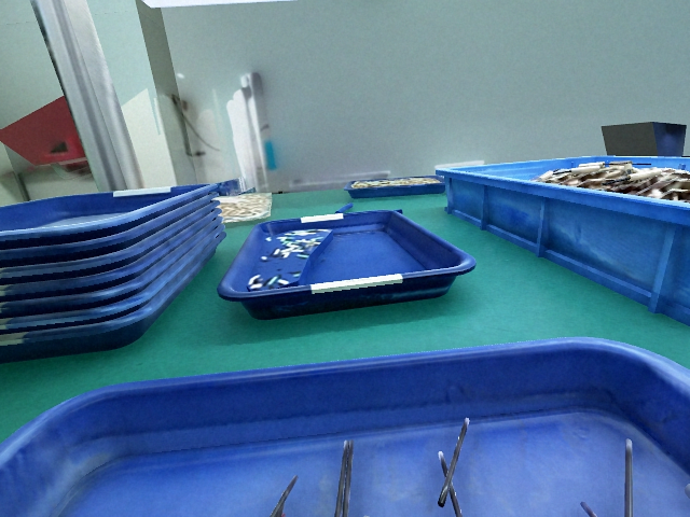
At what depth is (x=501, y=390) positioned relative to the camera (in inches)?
4.75

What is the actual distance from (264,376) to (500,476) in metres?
0.083

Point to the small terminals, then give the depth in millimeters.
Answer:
[302,248], 311 millimeters

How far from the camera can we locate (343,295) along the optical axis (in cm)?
20.2

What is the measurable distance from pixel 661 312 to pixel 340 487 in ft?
0.662

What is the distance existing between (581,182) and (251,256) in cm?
33.9

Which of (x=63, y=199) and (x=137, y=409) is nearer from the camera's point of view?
(x=137, y=409)

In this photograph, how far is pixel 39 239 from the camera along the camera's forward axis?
15.7 centimetres

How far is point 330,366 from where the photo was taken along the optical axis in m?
0.122

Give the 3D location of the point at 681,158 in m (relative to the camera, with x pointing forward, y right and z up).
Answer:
(0.369, 0.380, 0.112)

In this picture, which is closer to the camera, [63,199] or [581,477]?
[581,477]

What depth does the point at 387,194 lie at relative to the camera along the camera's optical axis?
0.664m

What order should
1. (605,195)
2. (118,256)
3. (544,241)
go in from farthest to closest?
(544,241) → (605,195) → (118,256)

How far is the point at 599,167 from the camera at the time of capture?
345mm

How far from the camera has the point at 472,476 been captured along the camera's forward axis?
3.93 inches

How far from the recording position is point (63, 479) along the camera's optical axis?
0.341ft

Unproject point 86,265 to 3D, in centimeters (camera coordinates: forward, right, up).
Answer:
(15.7, -12.4, -0.3)

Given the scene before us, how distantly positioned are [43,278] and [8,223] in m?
0.169

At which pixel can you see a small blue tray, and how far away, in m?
(423, 262), 0.273 m
